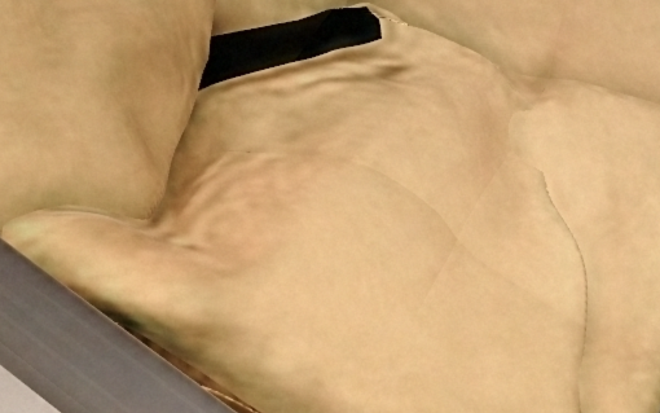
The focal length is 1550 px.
<question>What's the 3D distance the surface at (175, 341) to the surface at (211, 131), in mm?</question>
<answer>59 mm</answer>
<question>From this vantage point, how far off is the surface at (175, 341), in mm?</question>
<answer>231 mm</answer>
<question>Between the surface at (87, 158) and the surface at (220, 291), how far is it, in mm?</question>
<answer>38 mm</answer>
<question>Quick one: how much further out is the surface at (396, 216) than the surface at (12, 291), in mm?</question>
<answer>47 mm</answer>
<question>How far into the scene is the surface at (220, 291), counting from the camera, in mm?</question>
<answer>230 mm</answer>
<question>In this picture, how far from the camera is the surface at (491, 242), in mm?</question>
<answer>269 mm</answer>
<question>Depth reading at the surface at (211, 131), in mm?</question>
<answer>279 mm</answer>
<question>What depth would a depth sensor at the camera report for the surface at (87, 158), in mm?</question>
<answer>252 mm</answer>
